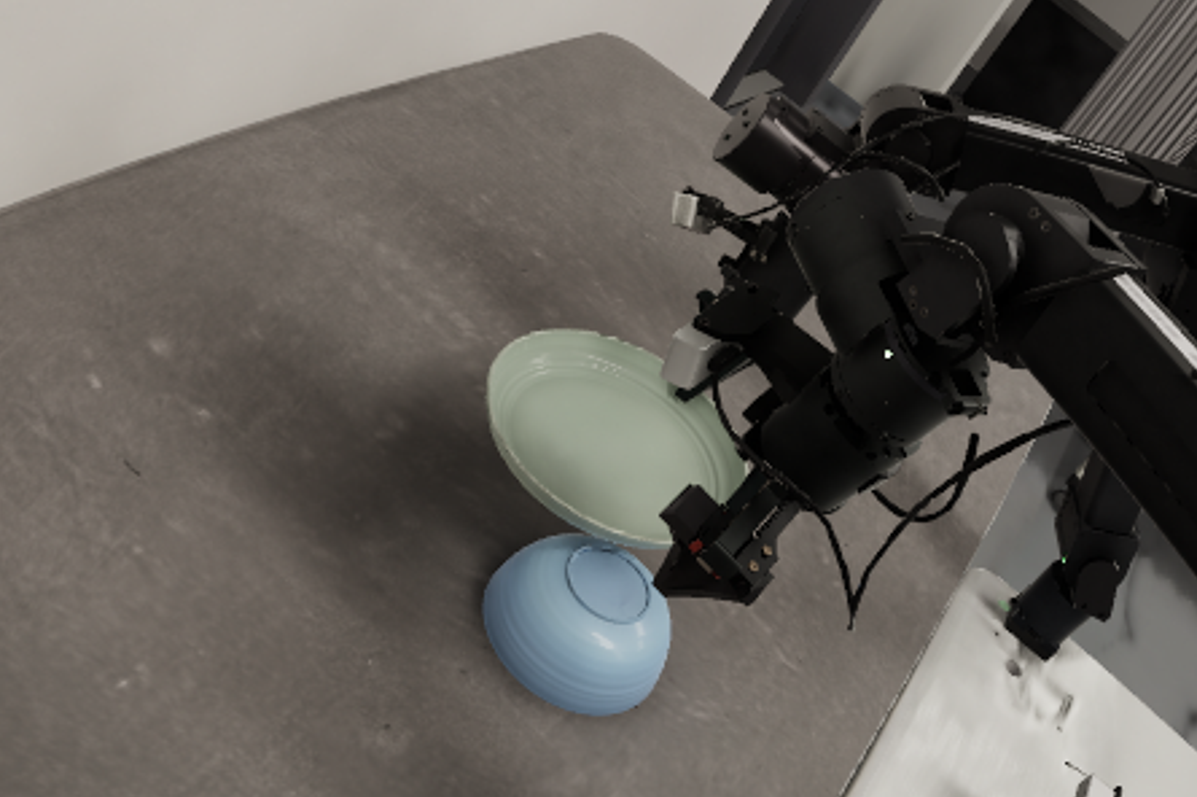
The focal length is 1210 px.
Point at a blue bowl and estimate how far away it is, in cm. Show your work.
Pixel: (576, 588)
Endpoints: (492, 578), (664, 665)
Span in pixels = √((664 − 492)² + (665 − 578)²) = 193 px
Real span ≈ 12.9 cm
Distance from the camera = focal length × real span / span in pixels = 1210 × 12.9 / 193 = 80.9 cm
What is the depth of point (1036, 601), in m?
1.038
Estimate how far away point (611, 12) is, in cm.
152.1
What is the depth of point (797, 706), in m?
0.883
